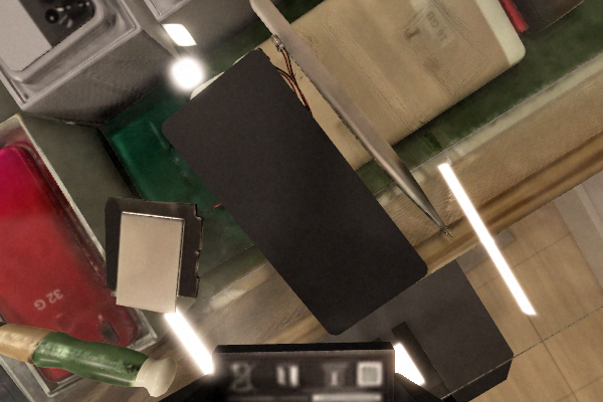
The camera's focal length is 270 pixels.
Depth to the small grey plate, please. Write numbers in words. Five inches.
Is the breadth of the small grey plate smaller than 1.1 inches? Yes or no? No.
